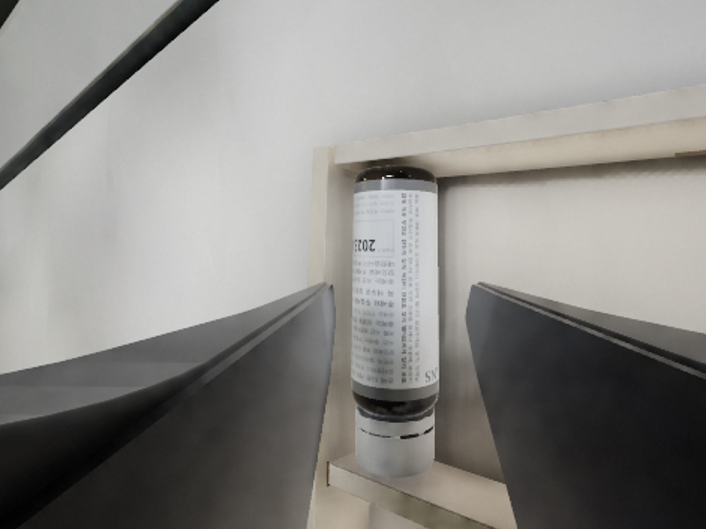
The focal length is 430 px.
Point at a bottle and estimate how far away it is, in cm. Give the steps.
Location: (406, 254)
Endpoints: (394, 164), (394, 418)
Apparent span = 418 − 164 = 254 px
Real span ≈ 6.3 cm
Distance from the camera = focal length × real span ÷ apparent span = 430 × 6.3 ÷ 254 = 10.7 cm
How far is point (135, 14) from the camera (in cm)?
25.3
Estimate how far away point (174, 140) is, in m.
0.218
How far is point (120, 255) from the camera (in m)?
0.241
